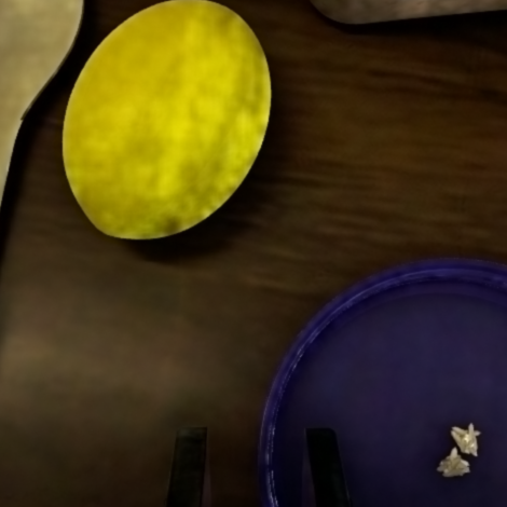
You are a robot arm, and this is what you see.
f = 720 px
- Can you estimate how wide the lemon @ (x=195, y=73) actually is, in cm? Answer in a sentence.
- The lemon @ (x=195, y=73) has a width of 4.6 cm.
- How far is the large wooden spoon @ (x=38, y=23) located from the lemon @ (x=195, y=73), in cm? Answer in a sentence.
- The distance of the large wooden spoon @ (x=38, y=23) from the lemon @ (x=195, y=73) is about 7.4 cm.
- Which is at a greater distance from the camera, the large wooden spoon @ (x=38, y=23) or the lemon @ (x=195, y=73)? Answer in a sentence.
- Looking at the large wooden spoon @ (x=38, y=23) and the lemon @ (x=195, y=73), the one further back is the large wooden spoon.
